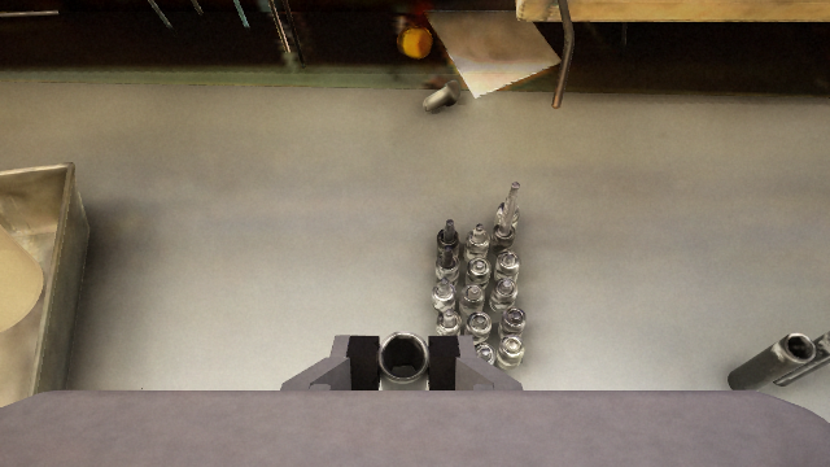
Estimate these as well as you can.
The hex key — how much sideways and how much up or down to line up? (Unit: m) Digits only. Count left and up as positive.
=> [-0.080, 0.073]
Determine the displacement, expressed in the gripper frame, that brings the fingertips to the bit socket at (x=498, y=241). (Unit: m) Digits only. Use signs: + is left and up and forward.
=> [-0.053, -0.018, 0.162]
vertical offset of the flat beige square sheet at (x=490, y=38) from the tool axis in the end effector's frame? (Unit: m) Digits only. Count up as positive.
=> 0.094
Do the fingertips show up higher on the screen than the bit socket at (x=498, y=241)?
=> no
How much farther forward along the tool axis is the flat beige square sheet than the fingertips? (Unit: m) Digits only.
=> 0.305
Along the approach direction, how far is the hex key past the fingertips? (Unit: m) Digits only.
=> 0.146
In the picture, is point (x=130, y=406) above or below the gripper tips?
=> below
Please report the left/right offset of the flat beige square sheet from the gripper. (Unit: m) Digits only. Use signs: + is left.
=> -0.061
